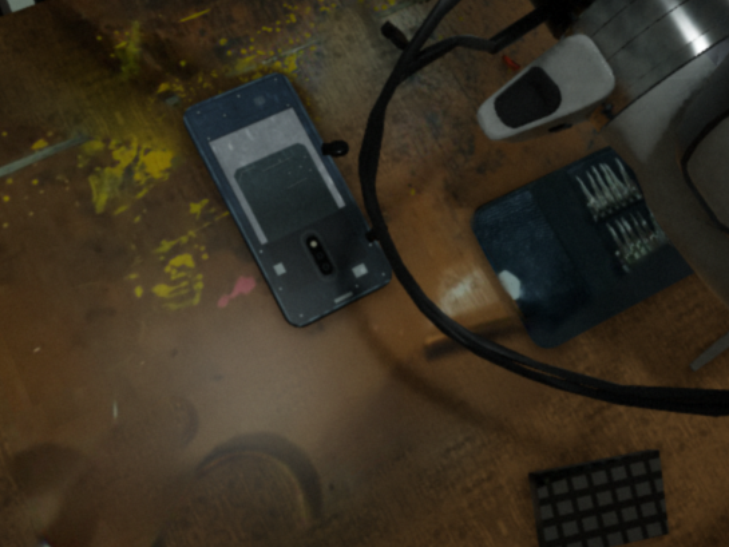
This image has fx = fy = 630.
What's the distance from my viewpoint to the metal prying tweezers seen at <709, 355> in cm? 45.5
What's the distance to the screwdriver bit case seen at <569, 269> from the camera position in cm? 45.3
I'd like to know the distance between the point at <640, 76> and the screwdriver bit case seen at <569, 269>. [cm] 19.0
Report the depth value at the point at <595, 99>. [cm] 29.9
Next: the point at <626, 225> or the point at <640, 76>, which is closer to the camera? point at <640, 76>
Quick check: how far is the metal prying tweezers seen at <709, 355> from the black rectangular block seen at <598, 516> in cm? 14.5
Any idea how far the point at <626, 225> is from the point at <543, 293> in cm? 8.3
